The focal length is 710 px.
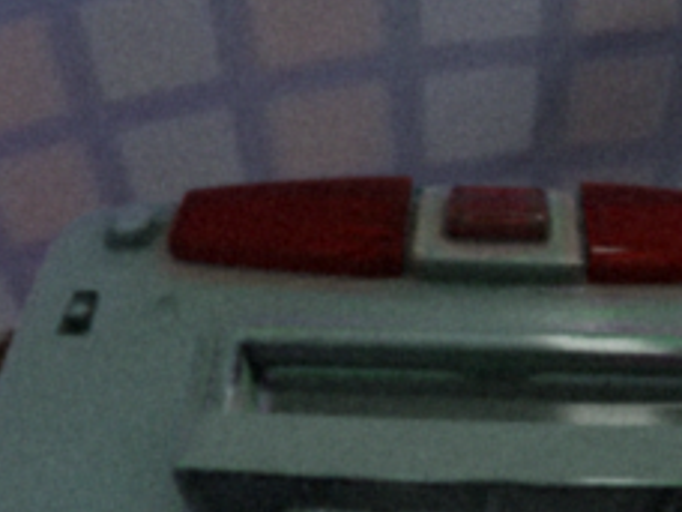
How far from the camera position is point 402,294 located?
146mm

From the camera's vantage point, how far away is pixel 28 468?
13.8 cm

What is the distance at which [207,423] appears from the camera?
0.348 ft

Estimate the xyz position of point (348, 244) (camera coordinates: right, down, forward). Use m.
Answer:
(0.002, -0.002, 0.147)

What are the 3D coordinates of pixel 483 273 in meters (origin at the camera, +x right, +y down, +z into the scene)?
(0.029, 0.004, 0.143)

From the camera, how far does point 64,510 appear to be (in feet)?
0.429

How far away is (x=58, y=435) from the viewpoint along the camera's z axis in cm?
14.1

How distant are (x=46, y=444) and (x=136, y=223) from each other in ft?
0.188

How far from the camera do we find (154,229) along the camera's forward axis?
17.1 cm

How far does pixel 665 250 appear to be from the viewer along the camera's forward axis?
13.4cm

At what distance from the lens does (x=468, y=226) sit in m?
0.145

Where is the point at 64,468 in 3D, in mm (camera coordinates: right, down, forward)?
(-59, 42, 136)

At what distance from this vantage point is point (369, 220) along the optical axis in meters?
0.151

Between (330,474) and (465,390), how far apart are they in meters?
0.053
